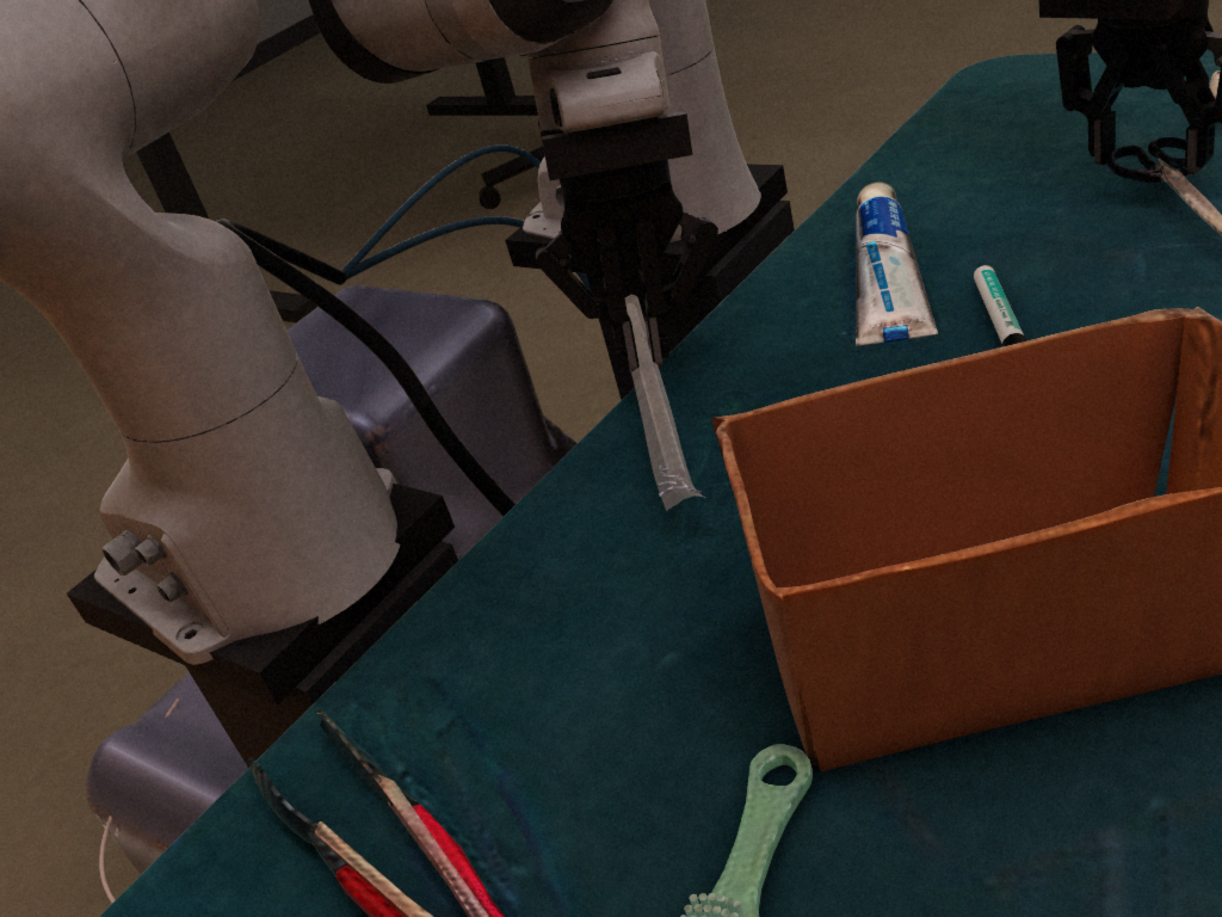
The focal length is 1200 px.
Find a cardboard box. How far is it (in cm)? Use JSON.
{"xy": [1044, 518], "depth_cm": 66.7}
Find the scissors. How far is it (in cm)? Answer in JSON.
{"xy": [1180, 180], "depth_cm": 90.2}
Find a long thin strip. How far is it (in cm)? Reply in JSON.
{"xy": [652, 388], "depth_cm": 82.6}
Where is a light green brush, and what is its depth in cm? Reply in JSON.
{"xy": [754, 850], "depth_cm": 54.4}
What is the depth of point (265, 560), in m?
0.710
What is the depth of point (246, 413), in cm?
67.2
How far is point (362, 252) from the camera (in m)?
1.069
